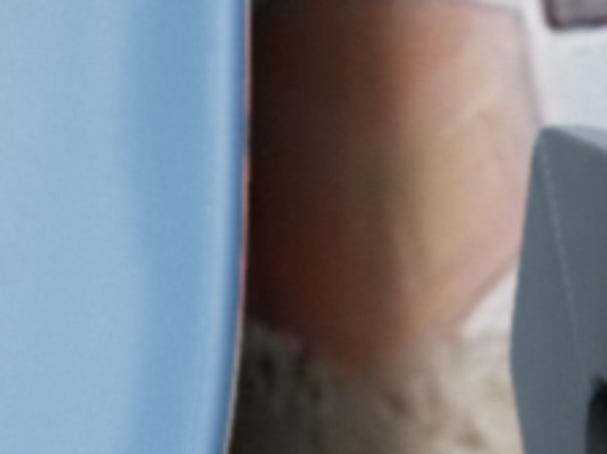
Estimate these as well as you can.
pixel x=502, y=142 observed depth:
141 millimetres
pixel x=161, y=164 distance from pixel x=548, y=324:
57 millimetres
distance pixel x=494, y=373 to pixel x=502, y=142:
18 millimetres
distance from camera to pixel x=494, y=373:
140 millimetres
